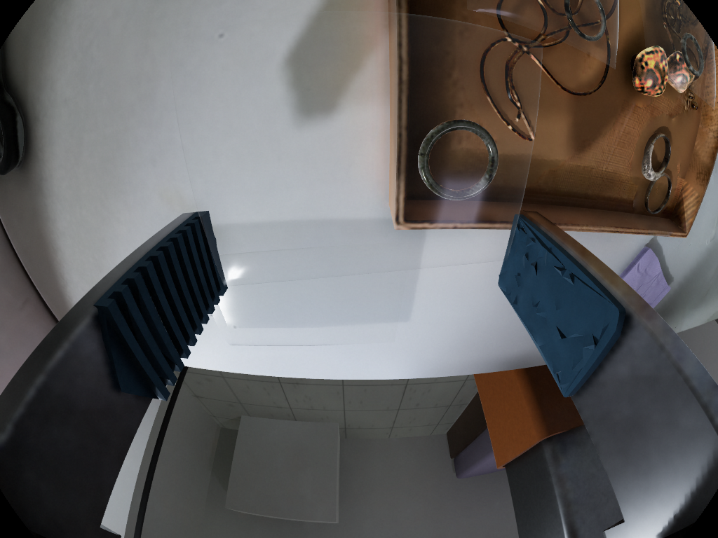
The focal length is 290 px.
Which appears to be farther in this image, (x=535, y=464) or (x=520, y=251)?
(x=535, y=464)

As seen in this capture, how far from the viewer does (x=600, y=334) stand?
0.117 feet

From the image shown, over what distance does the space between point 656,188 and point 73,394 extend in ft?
0.66

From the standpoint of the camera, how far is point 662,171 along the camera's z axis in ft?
0.24

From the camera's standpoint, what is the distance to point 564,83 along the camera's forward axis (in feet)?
0.21

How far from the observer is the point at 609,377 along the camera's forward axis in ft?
0.11

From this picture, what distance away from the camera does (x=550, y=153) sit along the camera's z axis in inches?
3.13

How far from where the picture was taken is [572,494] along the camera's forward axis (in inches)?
6.71

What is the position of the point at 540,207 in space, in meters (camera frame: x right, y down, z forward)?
(0.067, -0.023, 0.090)

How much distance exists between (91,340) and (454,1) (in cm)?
11.1

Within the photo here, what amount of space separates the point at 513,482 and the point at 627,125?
39.7 cm

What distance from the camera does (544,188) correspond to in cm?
8.8

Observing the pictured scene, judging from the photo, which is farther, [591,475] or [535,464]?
[535,464]

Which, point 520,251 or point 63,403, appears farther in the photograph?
point 520,251

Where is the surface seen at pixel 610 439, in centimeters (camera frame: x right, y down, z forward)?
(4.3, 2.9, 3.0)

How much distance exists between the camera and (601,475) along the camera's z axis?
177mm

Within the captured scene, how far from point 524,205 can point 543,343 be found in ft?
0.19

